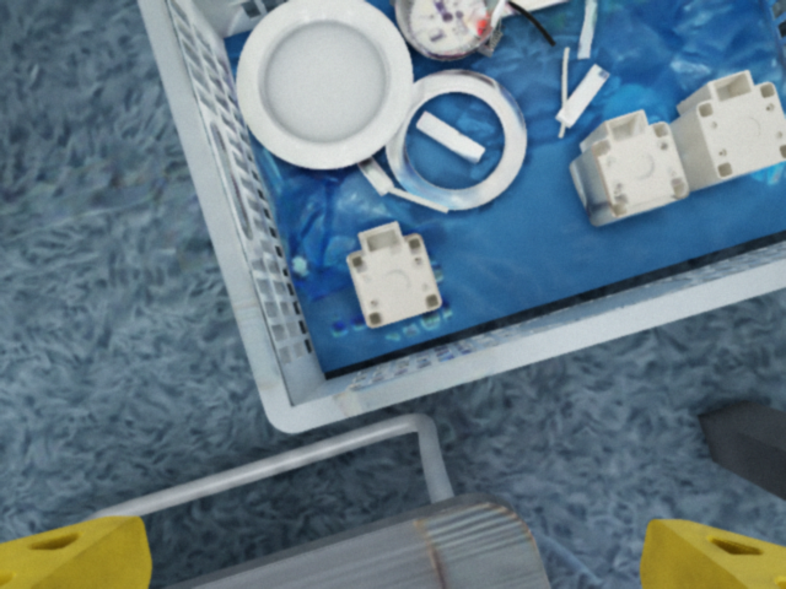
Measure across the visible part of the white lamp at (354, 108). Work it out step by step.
Physical size ≈ 13.5 cm
Edges: (253, 134), (411, 95)
Size in pixels = √((411 - 253)² + (134 - 95)²) = 163 px
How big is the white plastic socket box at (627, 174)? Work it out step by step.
Physical size ≈ 7.5 cm
Edges: (610, 119), (640, 213)
Size in pixels = √((640 - 610)² + (213 - 119)²) = 99 px
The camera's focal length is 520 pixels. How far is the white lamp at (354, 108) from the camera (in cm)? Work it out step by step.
Distance from the camera = focal length × physical size / size in pixels = 520 × 13.5 / 163 = 43.1 cm
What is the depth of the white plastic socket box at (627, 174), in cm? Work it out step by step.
Distance from the camera = focal length × physical size / size in pixels = 520 × 7.5 / 99 = 39.4 cm
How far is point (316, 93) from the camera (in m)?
0.443
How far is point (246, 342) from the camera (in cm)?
32.2
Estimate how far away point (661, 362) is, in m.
0.447
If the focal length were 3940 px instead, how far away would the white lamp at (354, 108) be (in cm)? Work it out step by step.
Distance from the camera = focal length × physical size / size in pixels = 3940 × 13.5 / 163 = 326.3 cm
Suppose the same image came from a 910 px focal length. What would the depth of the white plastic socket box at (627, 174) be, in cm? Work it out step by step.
Distance from the camera = focal length × physical size / size in pixels = 910 × 7.5 / 99 = 68.9 cm
